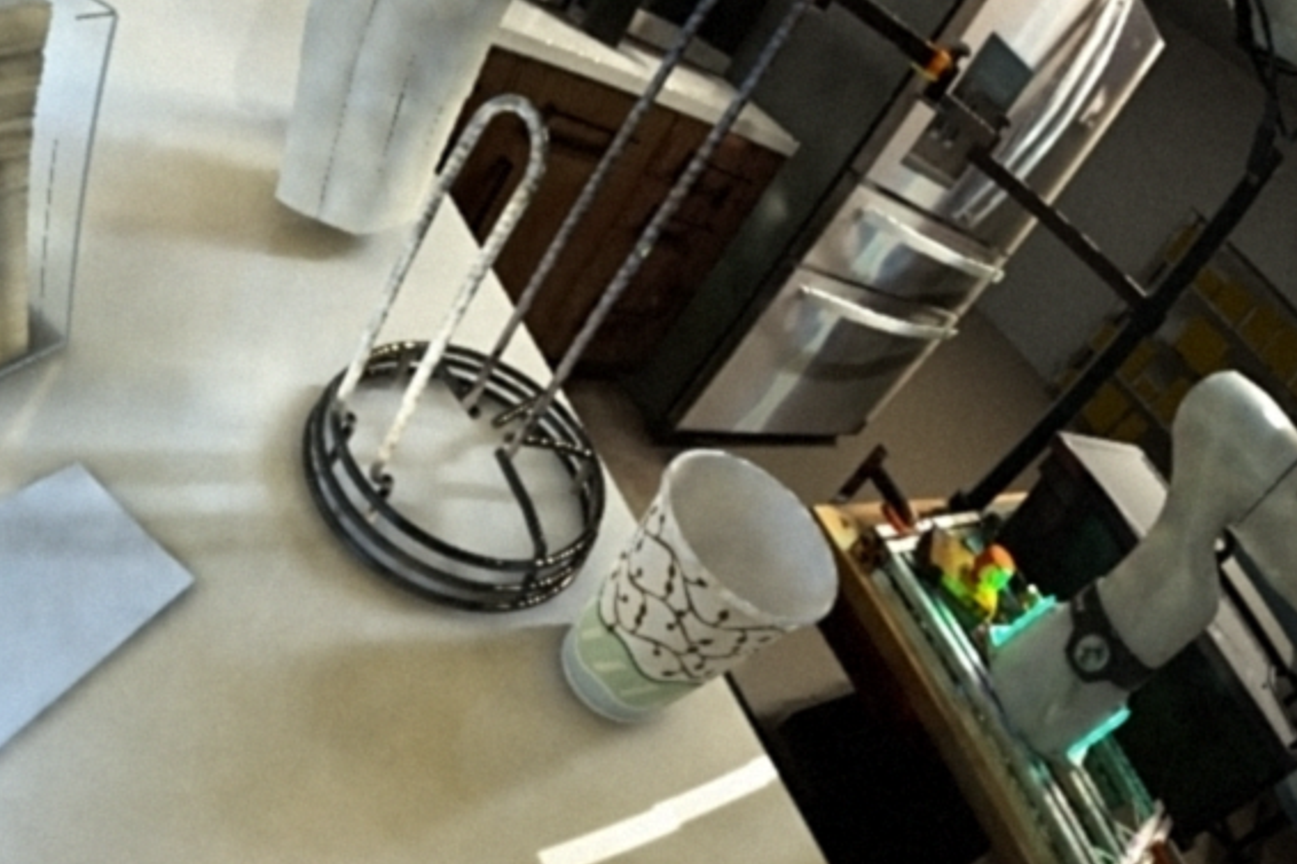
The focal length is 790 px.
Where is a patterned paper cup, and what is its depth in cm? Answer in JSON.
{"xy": [711, 542], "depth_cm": 36.2}
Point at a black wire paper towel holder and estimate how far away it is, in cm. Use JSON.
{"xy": [317, 415], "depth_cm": 37.4}
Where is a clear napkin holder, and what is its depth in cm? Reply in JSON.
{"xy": [88, 24], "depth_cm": 24.0}
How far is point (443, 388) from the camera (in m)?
0.468
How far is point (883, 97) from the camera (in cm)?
157.1
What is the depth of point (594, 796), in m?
0.312
